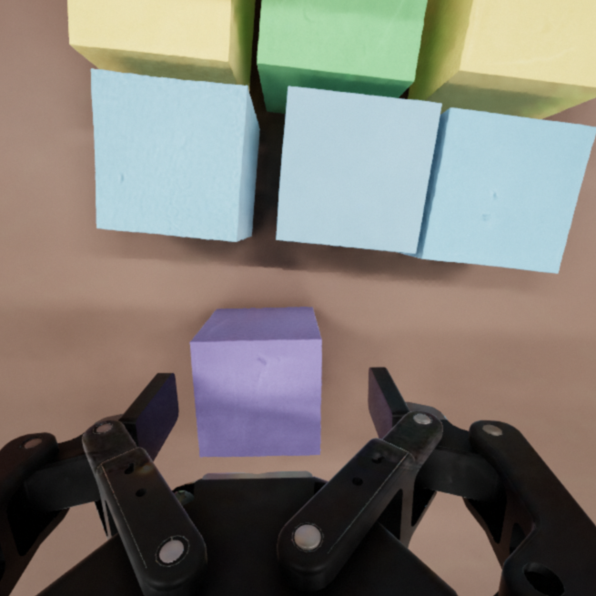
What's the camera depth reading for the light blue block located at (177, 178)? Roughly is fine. 0.14 meters
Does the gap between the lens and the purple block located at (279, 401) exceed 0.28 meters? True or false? false
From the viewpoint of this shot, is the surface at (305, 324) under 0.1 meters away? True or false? false
